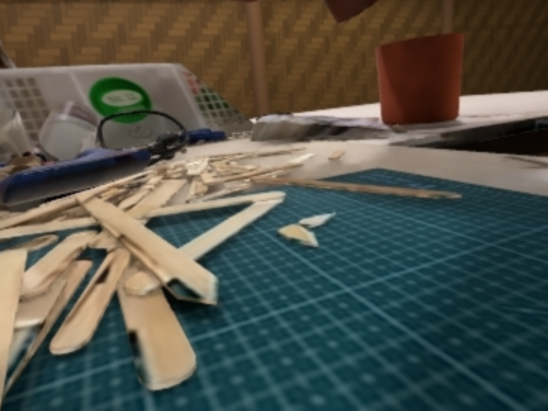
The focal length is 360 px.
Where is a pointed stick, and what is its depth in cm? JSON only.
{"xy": [163, 259], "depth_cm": 10.6}
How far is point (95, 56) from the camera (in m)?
1.344
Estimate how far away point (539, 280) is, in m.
0.085
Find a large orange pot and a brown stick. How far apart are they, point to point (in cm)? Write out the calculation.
Large orange pot: at (420, 82), depth ≈ 46.3 cm
Brown stick: at (303, 184), depth ≈ 19.8 cm
Difference in the image plane ≈ 24.1 cm
Depth difference = 46.3 − 19.8 = 26.5 cm
Straight-line distance = √(difference in the image plane² + depth difference²) = √(24.1² + 26.5²) = 35.8 cm
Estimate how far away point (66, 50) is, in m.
1.307
